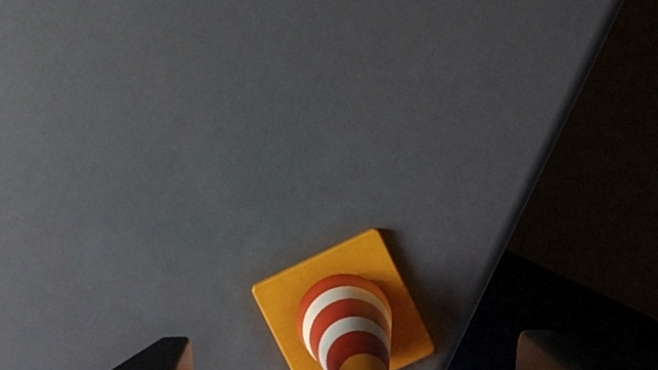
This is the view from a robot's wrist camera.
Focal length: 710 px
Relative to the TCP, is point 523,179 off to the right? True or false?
True.
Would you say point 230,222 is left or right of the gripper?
Left.
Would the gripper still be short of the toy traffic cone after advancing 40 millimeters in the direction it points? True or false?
False.
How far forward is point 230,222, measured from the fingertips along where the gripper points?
42 millimeters.
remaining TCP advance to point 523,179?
43 millimeters.
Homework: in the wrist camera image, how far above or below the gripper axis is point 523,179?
18 millimeters up.
